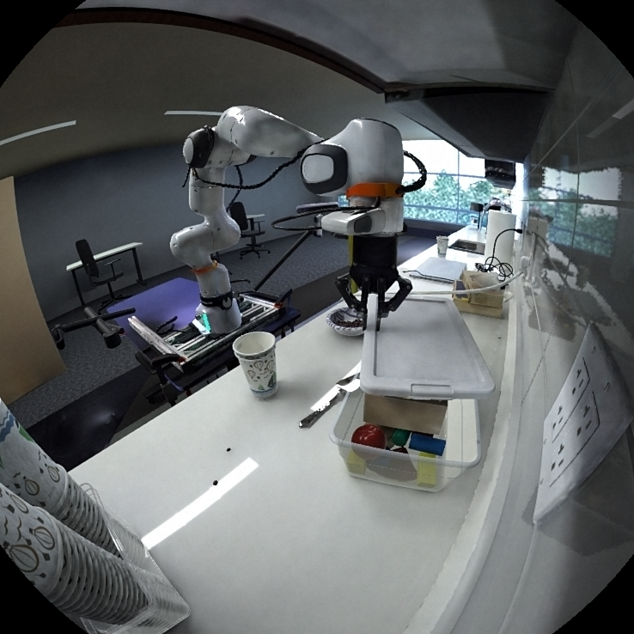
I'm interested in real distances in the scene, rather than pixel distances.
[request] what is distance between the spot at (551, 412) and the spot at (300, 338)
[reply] 66.1 cm
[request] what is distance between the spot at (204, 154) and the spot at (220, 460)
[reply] 66.4 cm
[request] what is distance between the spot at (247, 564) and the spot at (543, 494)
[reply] 35.1 cm
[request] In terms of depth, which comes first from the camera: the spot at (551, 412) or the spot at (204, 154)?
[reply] the spot at (551, 412)
